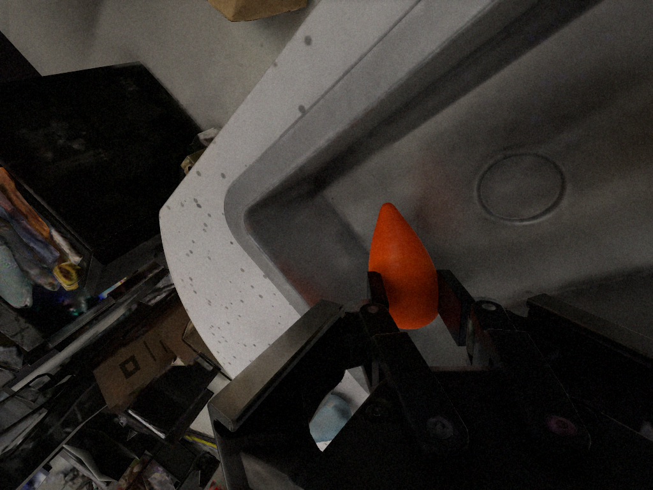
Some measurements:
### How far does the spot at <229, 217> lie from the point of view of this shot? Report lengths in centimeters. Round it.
~18cm

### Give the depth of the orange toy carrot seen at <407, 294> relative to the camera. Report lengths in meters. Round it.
~0.15m

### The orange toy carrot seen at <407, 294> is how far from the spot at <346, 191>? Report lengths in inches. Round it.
~3in

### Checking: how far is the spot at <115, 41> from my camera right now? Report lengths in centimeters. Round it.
~87cm

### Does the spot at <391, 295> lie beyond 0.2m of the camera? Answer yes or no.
no

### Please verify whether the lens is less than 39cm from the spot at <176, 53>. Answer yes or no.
no

